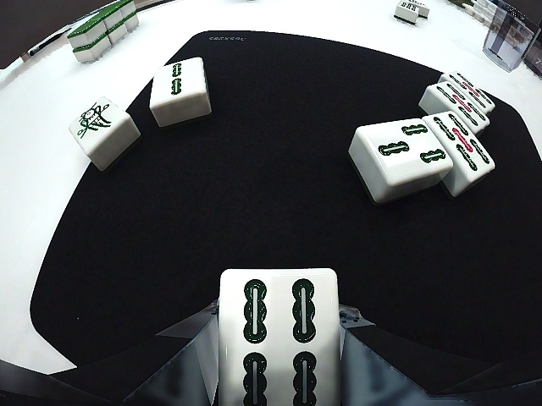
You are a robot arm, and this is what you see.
What's the distance from my viewpoint to the white mahjong tile located at (416,164)?
Options: 5 centimeters | 18 centimeters | 36 centimeters | 9 centimeters
Answer: 9 centimeters
Depth-wise, the clear container located at (494,46) or pixel (293,292): which comes first?
Options: pixel (293,292) | the clear container located at (494,46)
Answer: pixel (293,292)
As seen in the photo, which lies farther from the camera: pixel (317,290) or pixel (471,251)?
Options: pixel (471,251) | pixel (317,290)
Answer: pixel (471,251)
Range to pixel (490,326)?
Options: 12 centimeters | 19 centimeters | 8 centimeters | 5 centimeters
Answer: 8 centimeters
Can you tell how far pixel (219,160) is from the camera?
Options: 24 centimeters | 6 centimeters | 48 centimeters | 12 centimeters
Answer: 12 centimeters
Let me know the depth of pixel (120,121).
Options: 11 centimeters | 6 centimeters
Answer: 11 centimeters
how far away is pixel (465,277) from the camera in this shot
Options: 9 centimeters | 13 centimeters
Answer: 9 centimeters
